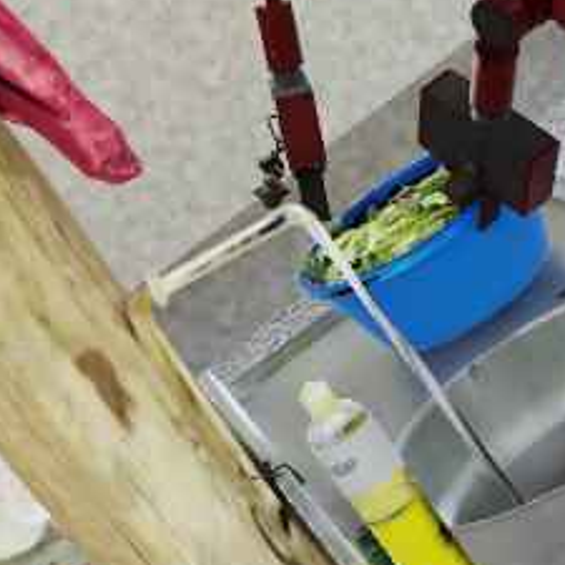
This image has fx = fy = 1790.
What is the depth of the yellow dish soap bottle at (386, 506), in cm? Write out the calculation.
True size ~ 5.6 cm
Opposite edges: (364, 522), (419, 483)
Apparent size = sqrt((419 - 364)**2 + (522 - 483)**2) = 67 px
Depth = focal length * true size / apparent size = 1790 * 5.6 / 67 = 149.6 cm
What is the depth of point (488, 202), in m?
1.884
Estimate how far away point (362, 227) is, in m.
2.136
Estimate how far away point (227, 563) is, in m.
1.750
